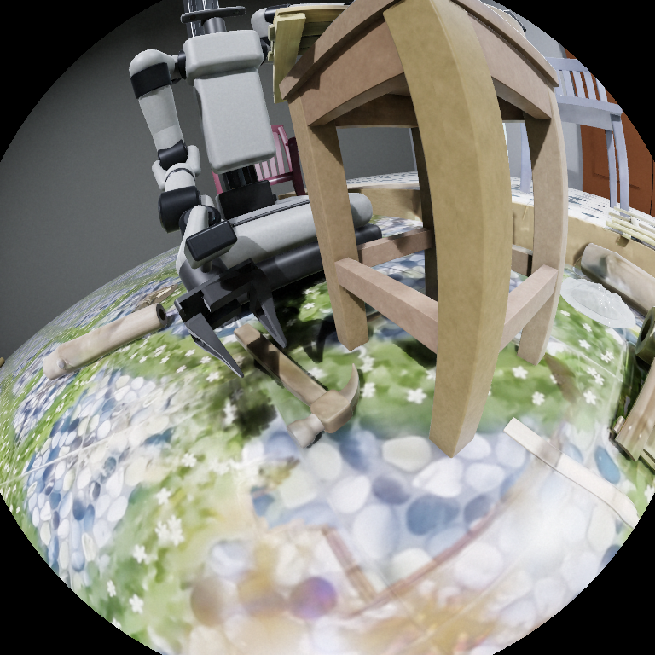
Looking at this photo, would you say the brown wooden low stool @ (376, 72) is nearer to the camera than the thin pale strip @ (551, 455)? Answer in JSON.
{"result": true}
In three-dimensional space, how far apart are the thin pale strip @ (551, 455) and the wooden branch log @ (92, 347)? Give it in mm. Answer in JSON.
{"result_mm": 951}
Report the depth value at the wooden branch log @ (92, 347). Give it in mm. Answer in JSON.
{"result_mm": 492}
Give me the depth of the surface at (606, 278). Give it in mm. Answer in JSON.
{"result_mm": 307}
